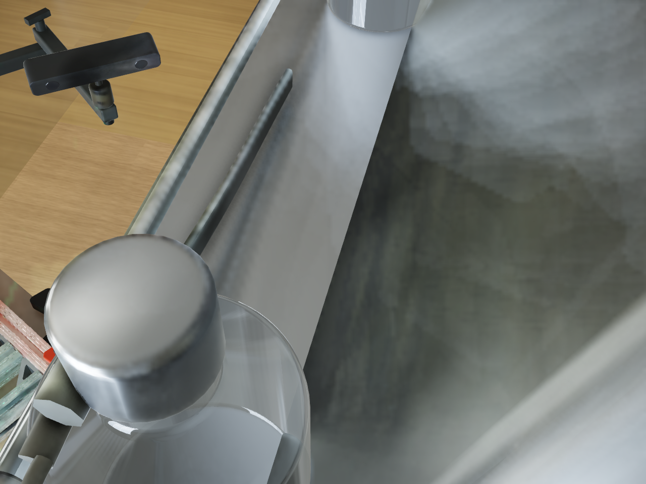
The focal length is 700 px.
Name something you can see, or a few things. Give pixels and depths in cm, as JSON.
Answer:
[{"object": "long thin metal bar", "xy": [253, 140], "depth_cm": 23.7}]

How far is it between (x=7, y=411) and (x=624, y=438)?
3.579 ft

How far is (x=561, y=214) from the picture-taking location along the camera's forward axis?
0.419 feet

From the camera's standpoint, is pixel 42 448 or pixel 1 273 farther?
pixel 1 273

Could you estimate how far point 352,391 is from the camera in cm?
16.6

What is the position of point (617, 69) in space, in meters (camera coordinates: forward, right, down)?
(0.137, 0.057, -0.034)

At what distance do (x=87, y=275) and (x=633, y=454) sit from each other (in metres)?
0.08

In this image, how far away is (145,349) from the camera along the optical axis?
100 mm

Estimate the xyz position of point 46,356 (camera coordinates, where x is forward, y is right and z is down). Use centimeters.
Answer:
(108.6, -42.6, 17.6)

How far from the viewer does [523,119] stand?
0.532 feet

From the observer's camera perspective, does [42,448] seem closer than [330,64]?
Yes

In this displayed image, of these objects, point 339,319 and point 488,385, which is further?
point 339,319

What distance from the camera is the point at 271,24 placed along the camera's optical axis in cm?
31.0

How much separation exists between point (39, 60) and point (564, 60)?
0.91 metres

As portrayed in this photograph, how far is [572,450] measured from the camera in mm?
100

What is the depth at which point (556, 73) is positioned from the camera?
160mm

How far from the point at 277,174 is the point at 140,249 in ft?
0.47

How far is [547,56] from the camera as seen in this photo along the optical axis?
16.9cm
